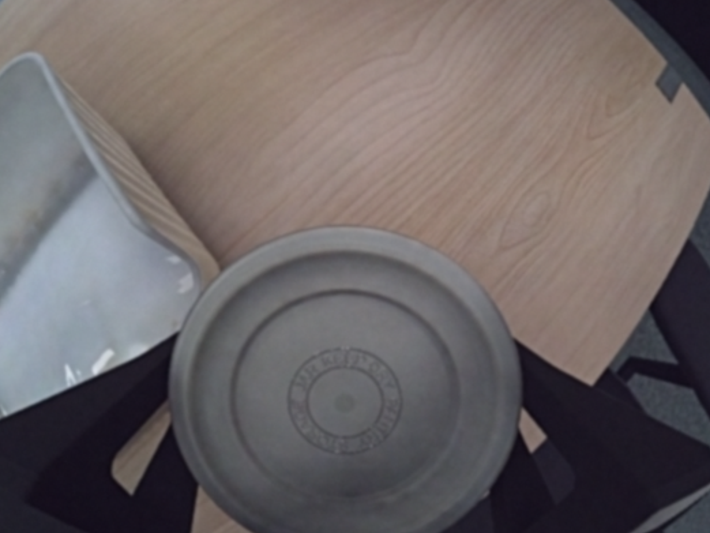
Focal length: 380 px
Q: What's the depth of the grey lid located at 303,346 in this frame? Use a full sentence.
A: The grey lid located at 303,346 has a depth from the camera of 84 millimetres.
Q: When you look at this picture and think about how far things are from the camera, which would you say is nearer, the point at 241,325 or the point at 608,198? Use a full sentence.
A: Between the point at 608,198 and the point at 241,325, the nearer to the camera turns out to be the point at 241,325.
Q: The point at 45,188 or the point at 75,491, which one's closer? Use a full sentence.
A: Of the point at 75,491 and the point at 45,188, the one in front from the camera's view is the point at 75,491.
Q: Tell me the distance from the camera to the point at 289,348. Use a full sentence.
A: The point at 289,348 is at a depth of 83 millimetres.
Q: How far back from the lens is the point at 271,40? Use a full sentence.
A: The scene depth at the point at 271,40 is 197 millimetres.
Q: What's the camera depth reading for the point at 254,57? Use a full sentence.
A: The distance between the lens and the point at 254,57 is 196 millimetres.
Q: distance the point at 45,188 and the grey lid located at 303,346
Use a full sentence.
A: The point at 45,188 and the grey lid located at 303,346 are 213 millimetres apart.
